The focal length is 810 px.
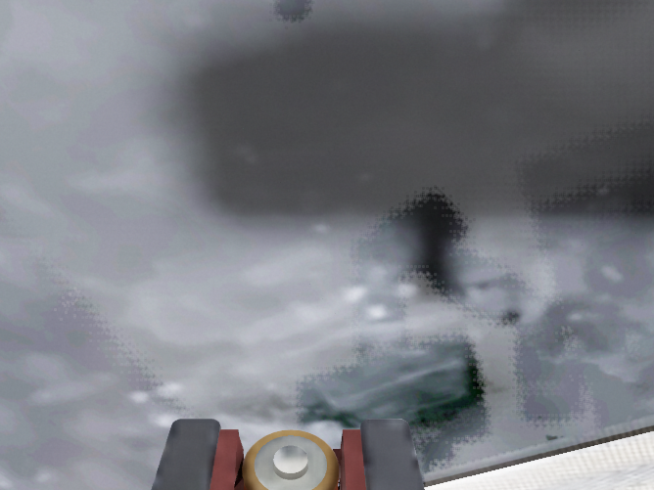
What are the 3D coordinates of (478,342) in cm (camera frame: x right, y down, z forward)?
(3.9, 2.5, 21.1)

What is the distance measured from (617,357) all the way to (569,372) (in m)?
0.01

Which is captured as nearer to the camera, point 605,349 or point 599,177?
point 599,177

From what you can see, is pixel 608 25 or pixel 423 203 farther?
pixel 423 203

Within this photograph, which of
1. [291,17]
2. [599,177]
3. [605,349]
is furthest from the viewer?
[605,349]

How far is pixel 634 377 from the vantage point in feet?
0.73

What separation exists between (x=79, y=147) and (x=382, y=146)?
62mm

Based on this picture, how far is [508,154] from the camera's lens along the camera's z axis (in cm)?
16.8

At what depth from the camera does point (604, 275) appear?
195 millimetres

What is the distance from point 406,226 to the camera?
0.18m

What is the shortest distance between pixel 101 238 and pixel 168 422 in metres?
0.07

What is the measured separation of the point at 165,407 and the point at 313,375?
0.144 feet

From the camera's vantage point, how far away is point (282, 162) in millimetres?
168

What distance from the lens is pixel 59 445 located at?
9.42 inches

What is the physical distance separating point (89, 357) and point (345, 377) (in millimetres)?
68

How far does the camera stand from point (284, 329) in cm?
20.5

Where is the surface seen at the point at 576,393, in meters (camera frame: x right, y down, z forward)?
(0.070, 0.042, 0.228)

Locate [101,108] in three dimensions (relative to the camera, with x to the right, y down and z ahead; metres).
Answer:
(-0.044, -0.027, 0.158)

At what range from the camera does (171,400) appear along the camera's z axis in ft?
0.74

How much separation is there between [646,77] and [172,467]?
0.395 feet

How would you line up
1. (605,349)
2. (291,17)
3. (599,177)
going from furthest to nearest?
(605,349)
(599,177)
(291,17)

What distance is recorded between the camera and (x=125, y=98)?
0.512 ft

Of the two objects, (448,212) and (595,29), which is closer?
(595,29)
